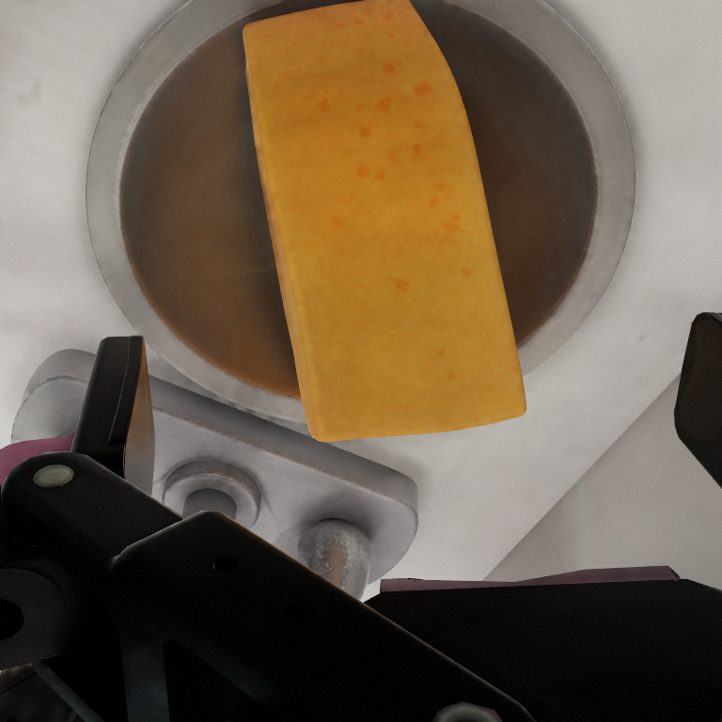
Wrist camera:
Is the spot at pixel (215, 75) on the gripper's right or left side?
Going by the photo, left.

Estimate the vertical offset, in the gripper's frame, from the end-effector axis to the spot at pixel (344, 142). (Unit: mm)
Shift 12 mm up.

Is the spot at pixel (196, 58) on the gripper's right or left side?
Going by the photo, left.

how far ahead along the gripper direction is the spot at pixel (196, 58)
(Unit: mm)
I'd say 163 mm.

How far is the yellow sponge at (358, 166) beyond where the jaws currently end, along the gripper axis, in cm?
8.4 cm more.

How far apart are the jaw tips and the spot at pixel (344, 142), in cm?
I'd put it at 8.7 cm.

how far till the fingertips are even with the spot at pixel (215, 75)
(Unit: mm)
183 mm in the pointing direction.

